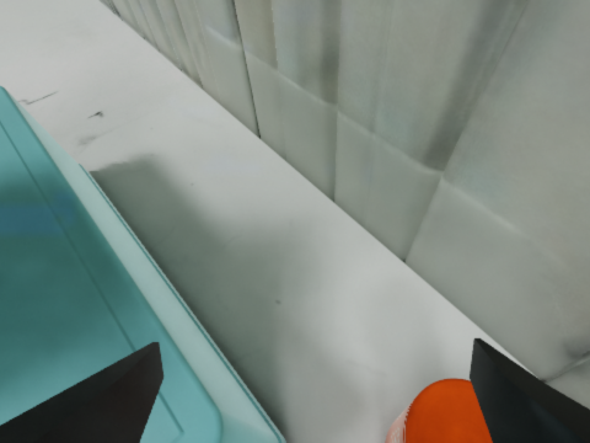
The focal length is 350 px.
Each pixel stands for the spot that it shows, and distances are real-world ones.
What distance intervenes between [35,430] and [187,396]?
0.256ft

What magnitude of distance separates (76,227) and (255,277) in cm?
12.3

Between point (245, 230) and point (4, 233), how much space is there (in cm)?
15.1

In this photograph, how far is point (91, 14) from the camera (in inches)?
22.82

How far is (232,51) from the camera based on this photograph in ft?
1.03

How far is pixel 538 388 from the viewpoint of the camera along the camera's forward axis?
6.2cm

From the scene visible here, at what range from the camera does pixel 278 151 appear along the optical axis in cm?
35.3

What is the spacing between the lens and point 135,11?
19.04 inches

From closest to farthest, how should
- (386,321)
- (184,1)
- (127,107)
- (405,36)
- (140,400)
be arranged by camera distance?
(140,400) → (405,36) → (386,321) → (184,1) → (127,107)

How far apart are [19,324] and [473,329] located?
24.7cm

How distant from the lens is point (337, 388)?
0.22 m

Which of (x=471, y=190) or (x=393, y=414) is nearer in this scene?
(x=471, y=190)

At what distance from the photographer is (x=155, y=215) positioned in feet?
1.05

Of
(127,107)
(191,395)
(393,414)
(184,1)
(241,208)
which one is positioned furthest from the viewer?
(127,107)

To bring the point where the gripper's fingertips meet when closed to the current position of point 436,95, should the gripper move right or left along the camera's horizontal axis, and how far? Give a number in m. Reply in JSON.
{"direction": "right", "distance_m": 0.062}

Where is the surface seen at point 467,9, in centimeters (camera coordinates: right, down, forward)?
(6.6, -8.1, 12.9)

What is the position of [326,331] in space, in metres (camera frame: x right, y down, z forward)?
(0.022, 0.076, 0.241)

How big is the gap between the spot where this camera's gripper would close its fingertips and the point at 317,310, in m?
0.17

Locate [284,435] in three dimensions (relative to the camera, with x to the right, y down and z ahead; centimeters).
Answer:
(-0.5, 12.5, 20.8)

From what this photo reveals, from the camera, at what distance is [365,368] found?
0.22m

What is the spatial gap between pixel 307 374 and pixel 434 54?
0.20 meters

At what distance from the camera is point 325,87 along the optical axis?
234 mm

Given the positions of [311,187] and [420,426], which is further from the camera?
[311,187]

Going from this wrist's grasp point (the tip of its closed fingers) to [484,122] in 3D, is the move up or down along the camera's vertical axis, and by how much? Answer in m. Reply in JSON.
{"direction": "up", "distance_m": 0.080}

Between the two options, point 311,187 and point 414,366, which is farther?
point 311,187

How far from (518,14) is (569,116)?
4.3cm

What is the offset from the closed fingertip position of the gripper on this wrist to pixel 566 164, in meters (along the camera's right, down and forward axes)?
(0.100, -0.058, 0.041)
